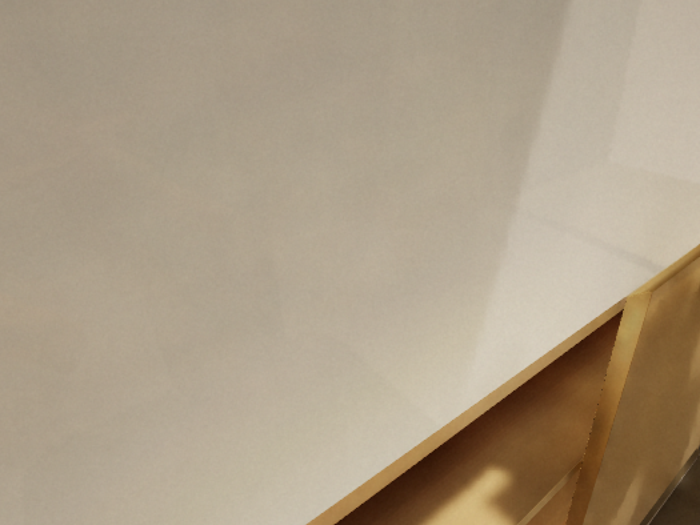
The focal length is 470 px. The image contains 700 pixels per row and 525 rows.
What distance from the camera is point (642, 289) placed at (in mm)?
349

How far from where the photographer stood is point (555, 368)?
1.962 ft

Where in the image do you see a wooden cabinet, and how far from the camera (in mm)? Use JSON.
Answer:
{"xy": [671, 327], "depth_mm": 399}

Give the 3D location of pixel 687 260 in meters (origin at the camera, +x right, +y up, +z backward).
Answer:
(0.299, 0.001, -0.371)

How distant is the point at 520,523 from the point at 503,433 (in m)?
0.10

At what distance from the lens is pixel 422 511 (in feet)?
1.48

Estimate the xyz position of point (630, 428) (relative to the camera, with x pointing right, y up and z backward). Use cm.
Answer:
(29.1, -17.4, -44.7)

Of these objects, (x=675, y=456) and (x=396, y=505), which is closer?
(x=396, y=505)

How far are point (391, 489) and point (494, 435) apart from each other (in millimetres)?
133

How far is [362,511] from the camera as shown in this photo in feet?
1.50

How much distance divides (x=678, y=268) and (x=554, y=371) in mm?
275

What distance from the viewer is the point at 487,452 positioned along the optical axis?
0.50 meters

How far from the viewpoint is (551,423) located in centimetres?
52.2

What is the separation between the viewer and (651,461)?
592 mm

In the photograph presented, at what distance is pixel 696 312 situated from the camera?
43.8 cm

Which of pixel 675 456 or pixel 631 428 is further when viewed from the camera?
pixel 675 456

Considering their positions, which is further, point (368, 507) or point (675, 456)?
point (675, 456)

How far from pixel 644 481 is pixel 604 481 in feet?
0.76
